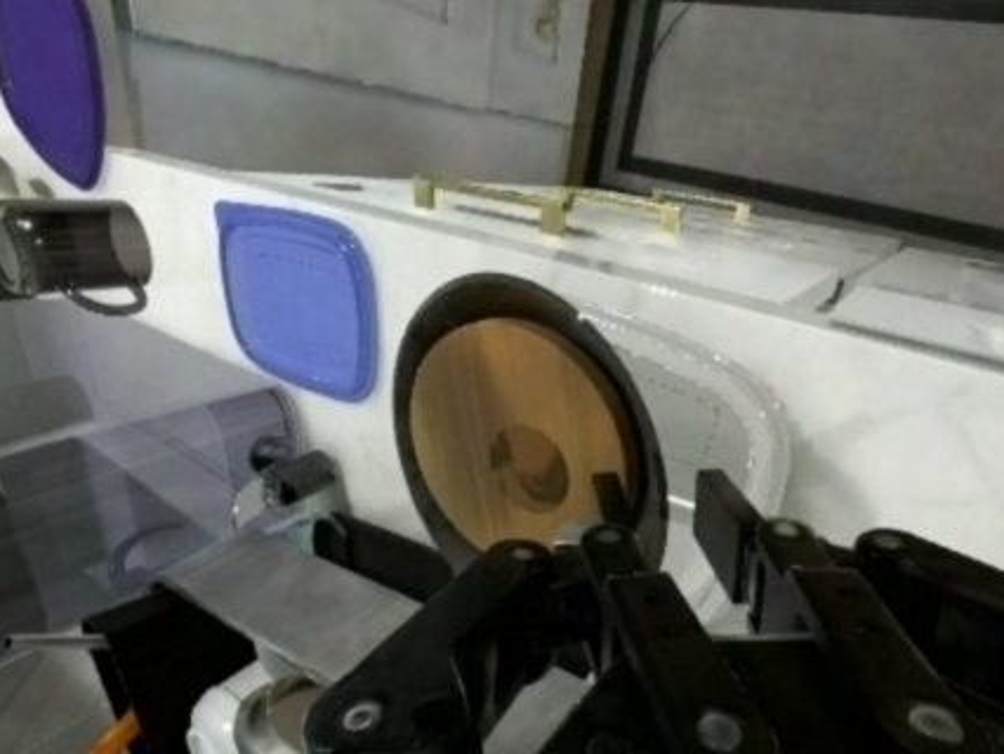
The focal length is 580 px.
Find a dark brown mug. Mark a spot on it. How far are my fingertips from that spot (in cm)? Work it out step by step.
Where the fingertips would meet: at (655, 507), depth ~ 16.9 cm
Dark brown mug: at (24, 234), depth ~ 41.9 cm
Forward = object depth - fingertip depth = 41.9 - 16.9 = 25.0 cm
Right of the fingertips ~ -40.9 cm
Down from the fingertips ~ -17.5 cm
Total distance = sqrt(forward**2 + right**2 + down**2) = sqrt(25.0**2 + (-40.9)**2 + (-17.5)**2) = 51.0 cm
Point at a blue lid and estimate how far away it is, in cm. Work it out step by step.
Position in the image: (267, 276)
Edges: (292, 210), (304, 388)
Size in pixels = sqrt((304 - 292)**2 + (388 - 210)**2) = 178 px
Real size ~ 11.7 cm
Distance = focal length * real size / size in pixels = 580 * 11.7 / 178 = 38.1 cm
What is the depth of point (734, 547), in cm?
13.5
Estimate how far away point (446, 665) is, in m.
0.09
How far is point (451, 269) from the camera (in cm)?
31.4
